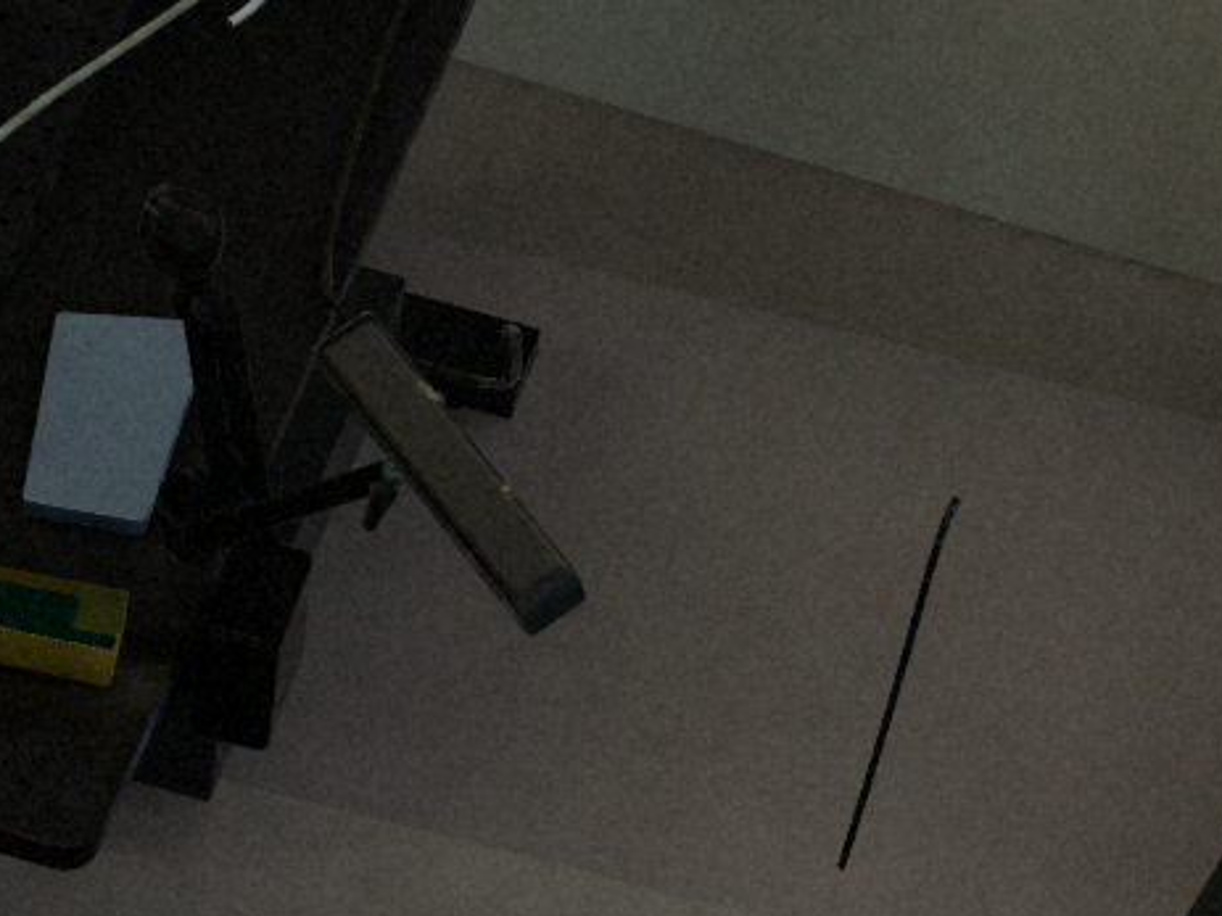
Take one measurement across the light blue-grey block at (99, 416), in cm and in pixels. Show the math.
Physical size ~ 7.1 cm
Endpoints: (39, 406), (179, 431)
Size in pixels = sqrt((179 - 39)**2 + (431 - 406)**2) = 142 px
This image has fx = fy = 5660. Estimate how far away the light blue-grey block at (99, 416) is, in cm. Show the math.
Distance = focal length * physical size / size in pixels = 5660 * 7.1 / 142 = 283.0 cm
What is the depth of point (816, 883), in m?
3.655
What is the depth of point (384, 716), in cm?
371.8
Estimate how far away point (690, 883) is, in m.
3.646
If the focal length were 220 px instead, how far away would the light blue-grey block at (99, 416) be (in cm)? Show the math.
Distance = focal length * physical size / size in pixels = 220 * 7.1 / 142 = 11.0 cm
